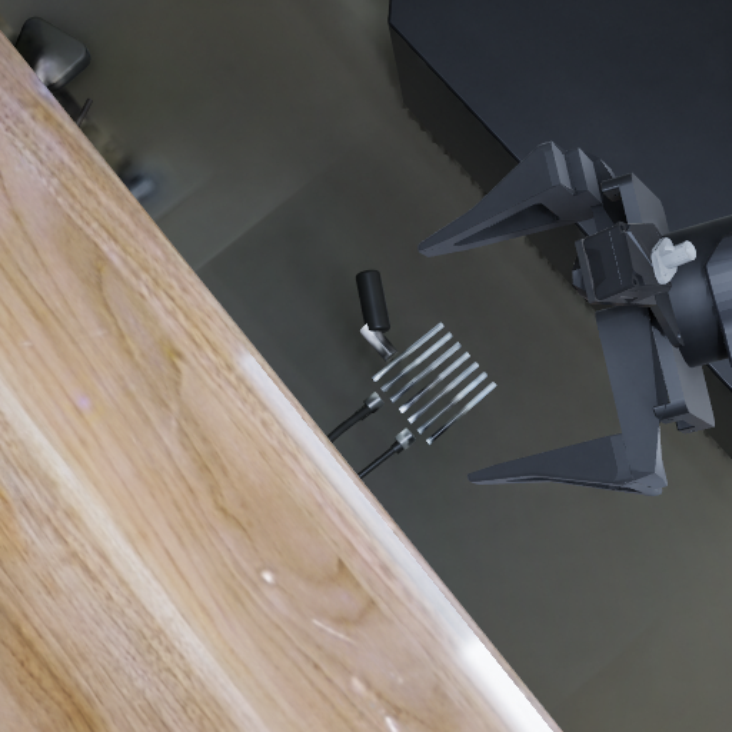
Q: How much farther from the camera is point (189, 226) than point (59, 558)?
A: 3.1 feet
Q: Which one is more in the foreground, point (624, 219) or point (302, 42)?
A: Point (624, 219)
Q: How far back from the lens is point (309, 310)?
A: 6.4 feet
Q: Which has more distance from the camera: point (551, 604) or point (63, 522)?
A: Point (551, 604)
